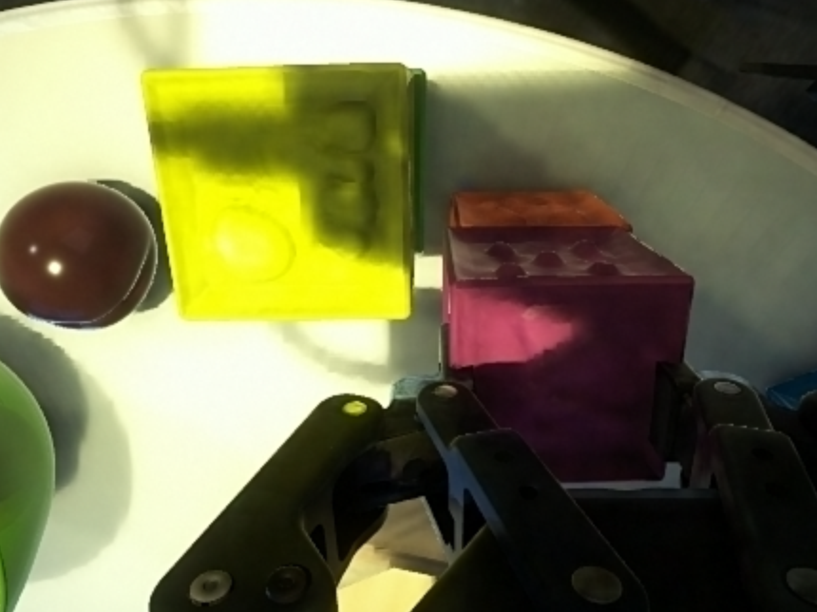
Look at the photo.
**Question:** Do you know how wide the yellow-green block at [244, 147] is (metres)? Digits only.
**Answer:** 0.054

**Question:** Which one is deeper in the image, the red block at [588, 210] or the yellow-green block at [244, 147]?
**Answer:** red block

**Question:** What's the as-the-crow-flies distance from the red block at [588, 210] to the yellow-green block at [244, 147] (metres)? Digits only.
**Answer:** 0.128

